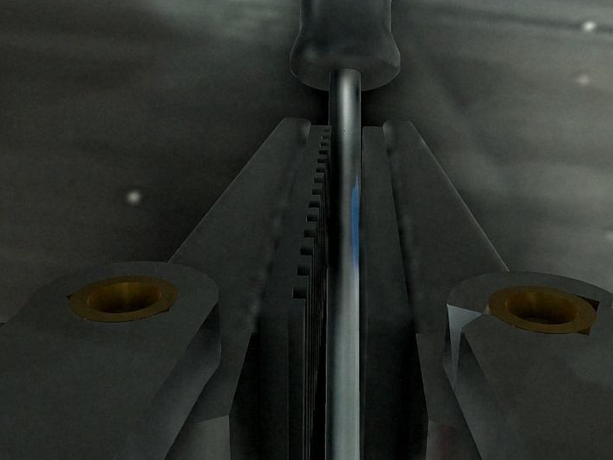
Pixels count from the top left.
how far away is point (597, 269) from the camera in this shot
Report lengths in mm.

126 millimeters

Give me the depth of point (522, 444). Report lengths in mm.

30 millimeters

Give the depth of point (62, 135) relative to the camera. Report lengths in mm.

135 millimeters

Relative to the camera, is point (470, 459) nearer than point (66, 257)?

yes

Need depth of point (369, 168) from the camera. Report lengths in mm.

89 millimeters

